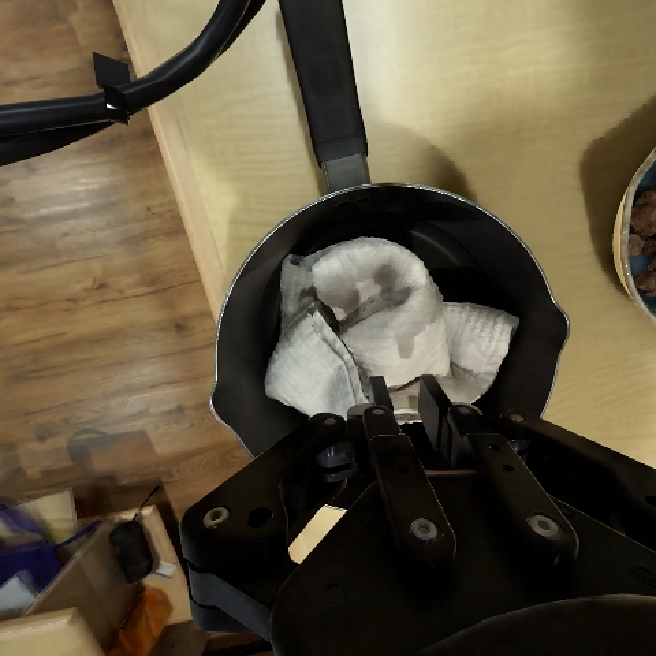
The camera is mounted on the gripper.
how far sideways is pixel [325, 226] from the tool tip
Tell me briefly.
=> Just about 43 mm to the left.
How far is pixel [511, 134] from my fingertips? Answer in a sentence.
=> It's 218 mm.
Vertical offset of pixel [325, 226] w.r.t. gripper axis, end-effector frame. Answer in a sentence.
=> Nudge it 91 mm up.
How far does the hand need to go straight ahead to be even with pixel [325, 226]? Tell me briefly.
=> Still 99 mm.
